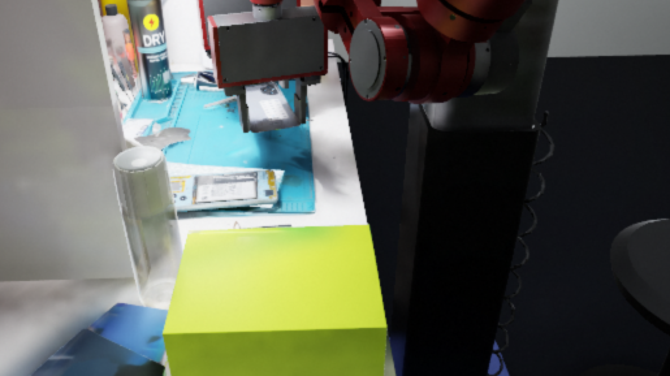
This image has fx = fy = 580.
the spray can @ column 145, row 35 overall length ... 17.7 centimeters.
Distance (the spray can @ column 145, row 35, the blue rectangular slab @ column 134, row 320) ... 52.4 centimeters.
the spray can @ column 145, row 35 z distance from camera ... 95.6 centimeters.
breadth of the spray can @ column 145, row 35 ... 5.4 centimeters.
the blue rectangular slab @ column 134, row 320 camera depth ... 57.7 centimeters.
